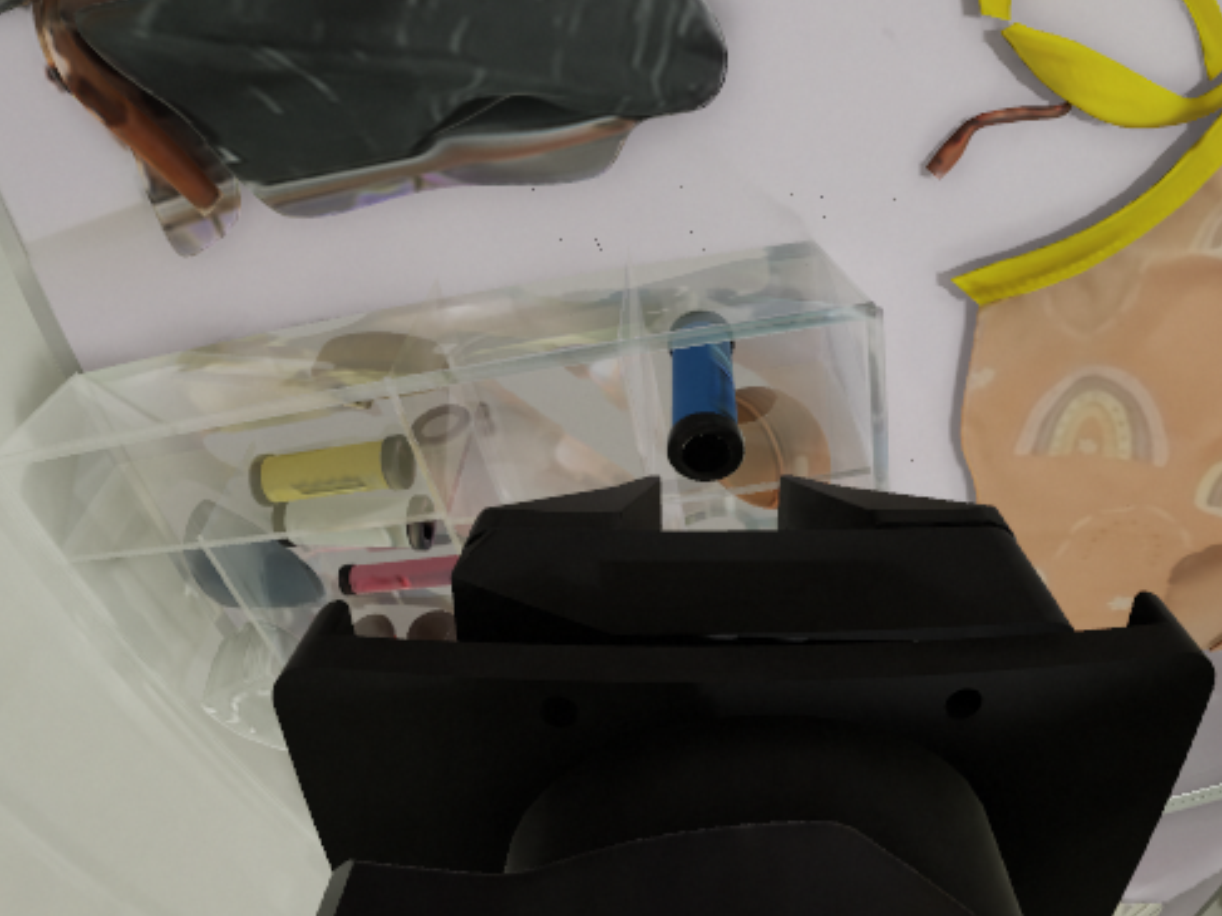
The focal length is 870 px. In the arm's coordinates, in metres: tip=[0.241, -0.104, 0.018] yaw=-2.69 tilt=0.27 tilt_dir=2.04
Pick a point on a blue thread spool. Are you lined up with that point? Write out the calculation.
Blue thread spool: pixel (696, 430)
Going straight down, the gripper lands at: (713, 390)
Offset right in the image ~ -0.004 m
Offset up in the image ~ 0.002 m
Image right, in the arm's axes = (cos(yaw), sin(yaw)) = (cos(-2.69), sin(-2.69)) = (-0.900, -0.436)
Image up, in the arm's axes = (-sin(yaw), cos(yaw)) = (0.436, -0.900)
Move = offset right * image right + offset up * image up = -0.004 * (-0.900, -0.436) + 0.002 * (0.436, -0.900) = (0.004, 0.000) m
Goal = tip + move = (0.241, -0.104) + (0.004, 0.000) = (0.245, -0.104) m
Length of the move = sqrt(0.004**2 + 0.000**2) = 0.004 m
Lined up (within 0.02 m)? 0.004 < 0.02, so yes
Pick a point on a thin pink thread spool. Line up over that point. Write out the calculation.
Thin pink thread spool: pixel (410, 580)
Going straight down, the gripper lands at: (713, 390)
Offset right in the image ~ -0.103 m
Offset up in the image ~ -0.095 m
Image right, in the arm's axes = (cos(yaw), sin(yaw)) = (cos(-2.69), sin(-2.69)) = (-0.900, -0.436)
Image up, in the arm's axes = (-sin(yaw), cos(yaw)) = (0.436, -0.900)
Move = offset right * image right + offset up * image up = -0.103 * (-0.900, -0.436) + (-0.095) * (0.436, -0.900) = (0.051, 0.130) m
Goal = tip + move = (0.241, -0.104) + (0.051, 0.130) = (0.292, 0.026) m
Length of the move = sqrt(0.051**2 + 0.130**2) = 0.140 m
Already lined up (within 0.02 m)? 0.140 >= 0.02, so no
